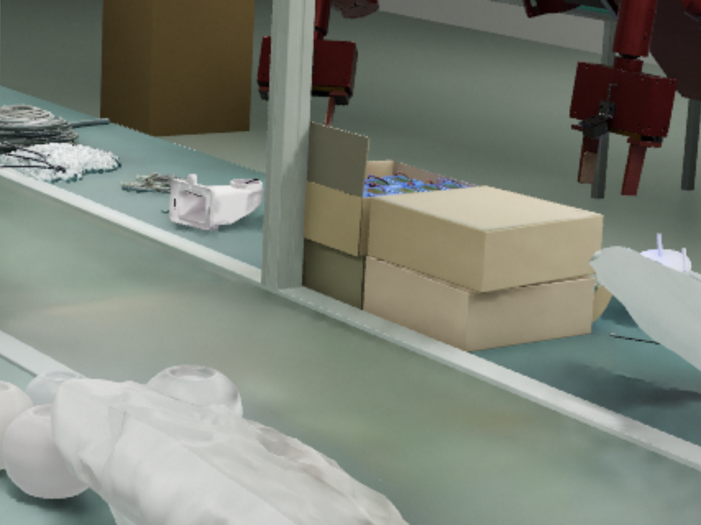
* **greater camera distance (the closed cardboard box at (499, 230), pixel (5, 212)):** pixel (5, 212)
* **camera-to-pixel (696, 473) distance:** 2.05 m
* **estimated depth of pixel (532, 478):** 2.01 m
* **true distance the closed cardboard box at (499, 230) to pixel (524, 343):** 0.16 m
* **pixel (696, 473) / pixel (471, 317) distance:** 0.46 m
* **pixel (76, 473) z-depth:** 1.72 m
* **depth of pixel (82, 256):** 2.84 m
